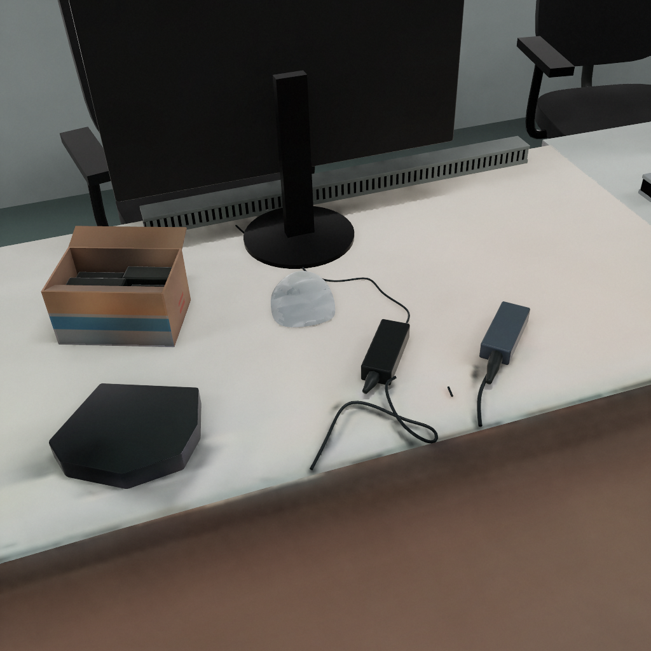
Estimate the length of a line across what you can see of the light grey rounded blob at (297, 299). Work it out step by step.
Actual size ≈ 10.0 cm
Edges: (270, 305), (331, 292)
Size in pixels = sqrt((331 - 270)^2 + (305 - 292)^2) = 62 px
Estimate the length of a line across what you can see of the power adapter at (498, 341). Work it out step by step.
Actual size ≈ 4.9 cm
Edges: (485, 335), (515, 349)
Size in pixels = sqrt((515 - 485)^2 + (349 - 335)^2) = 33 px
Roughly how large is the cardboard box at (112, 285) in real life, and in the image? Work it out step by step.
Actual size ≈ 21.2 cm
Edges: (45, 285), (188, 287)
Size in pixels = sqrt((188 - 45)^2 + (287 - 285)^2) = 143 px
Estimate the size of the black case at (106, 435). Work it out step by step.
Actual size ≈ 18.4 cm
Edges: (55, 433), (200, 439)
Size in pixels = sqrt((200 - 55)^2 + (439 - 433)^2) = 145 px
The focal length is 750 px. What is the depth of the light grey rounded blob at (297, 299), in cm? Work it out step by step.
Distance = focal length * actual size / size in pixels = 750 * 10.0 / 62 = 121.0 cm
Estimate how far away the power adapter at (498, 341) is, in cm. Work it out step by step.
Distance = focal length * actual size / size in pixels = 750 * 4.9 / 33 = 111.4 cm
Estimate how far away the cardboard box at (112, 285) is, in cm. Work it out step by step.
Distance = focal length * actual size / size in pixels = 750 * 21.2 / 143 = 111.2 cm
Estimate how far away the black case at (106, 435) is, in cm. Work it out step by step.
Distance = focal length * actual size / size in pixels = 750 * 18.4 / 145 = 95.2 cm
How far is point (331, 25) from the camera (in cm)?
115.6
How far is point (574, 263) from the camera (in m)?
1.273
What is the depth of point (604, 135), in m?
1.649
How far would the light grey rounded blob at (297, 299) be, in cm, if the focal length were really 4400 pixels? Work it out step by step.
Distance = focal length * actual size / size in pixels = 4400 * 10.0 / 62 = 709.7 cm
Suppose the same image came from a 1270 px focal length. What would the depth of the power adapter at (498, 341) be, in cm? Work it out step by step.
Distance = focal length * actual size / size in pixels = 1270 * 4.9 / 33 = 188.6 cm
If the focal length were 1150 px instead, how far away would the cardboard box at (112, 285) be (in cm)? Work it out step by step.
Distance = focal length * actual size / size in pixels = 1150 * 21.2 / 143 = 170.5 cm
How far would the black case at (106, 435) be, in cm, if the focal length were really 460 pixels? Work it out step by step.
Distance = focal length * actual size / size in pixels = 460 * 18.4 / 145 = 58.4 cm
